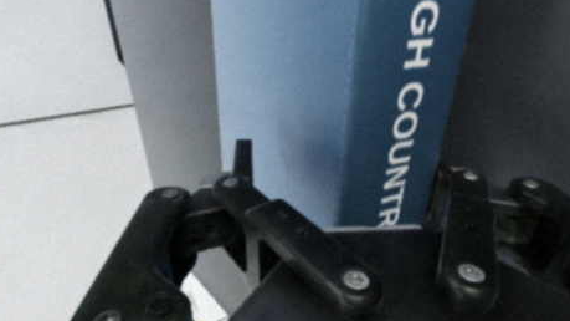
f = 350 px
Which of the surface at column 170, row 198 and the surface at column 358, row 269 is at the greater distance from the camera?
The surface at column 170, row 198.
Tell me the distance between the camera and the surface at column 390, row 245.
9.3 cm.
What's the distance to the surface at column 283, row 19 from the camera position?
14.4 cm.
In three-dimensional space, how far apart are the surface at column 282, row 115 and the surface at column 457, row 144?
9.2 cm.
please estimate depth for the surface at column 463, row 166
18.0 cm.
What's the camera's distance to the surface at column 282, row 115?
16.2 cm.
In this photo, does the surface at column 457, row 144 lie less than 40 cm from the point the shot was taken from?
Yes.
